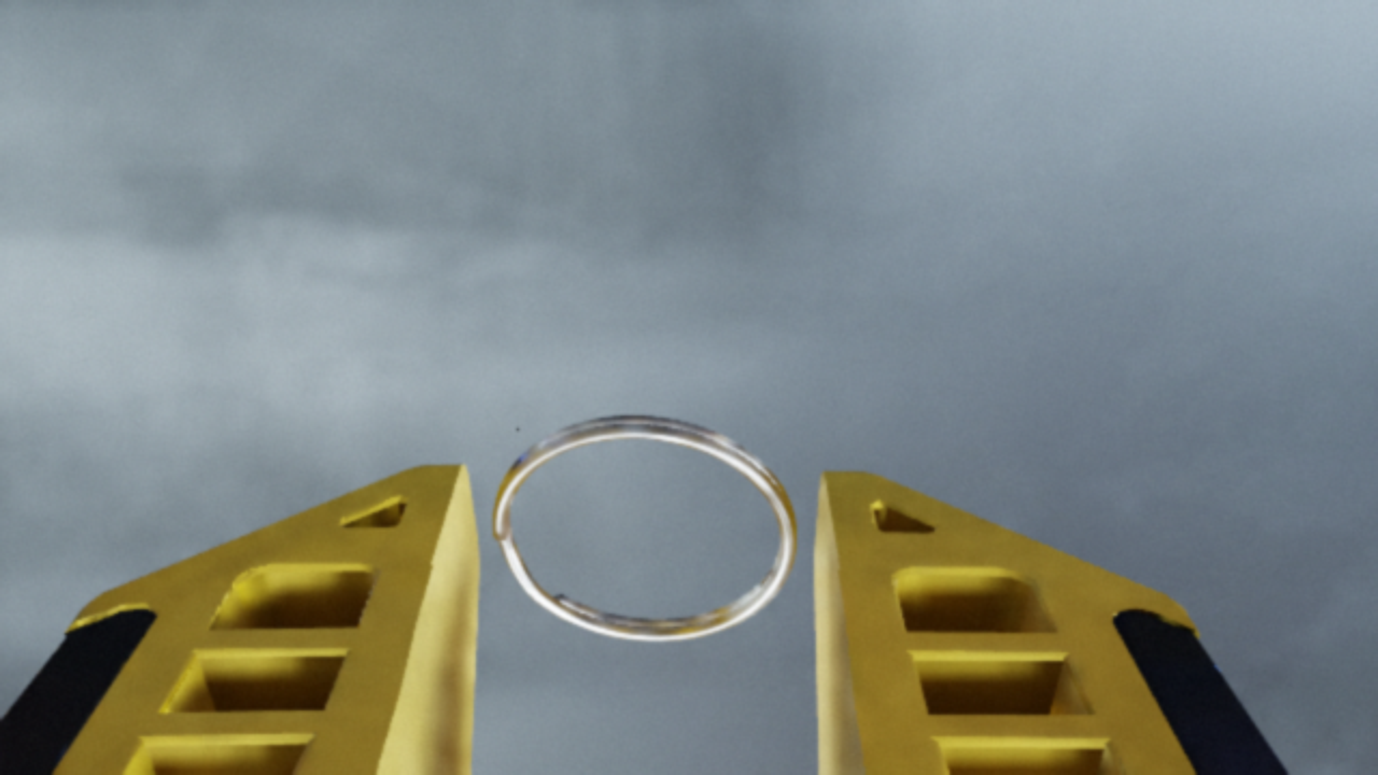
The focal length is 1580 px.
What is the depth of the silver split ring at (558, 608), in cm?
14.6
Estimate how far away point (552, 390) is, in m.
0.18
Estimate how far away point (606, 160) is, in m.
0.16
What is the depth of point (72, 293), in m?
0.17
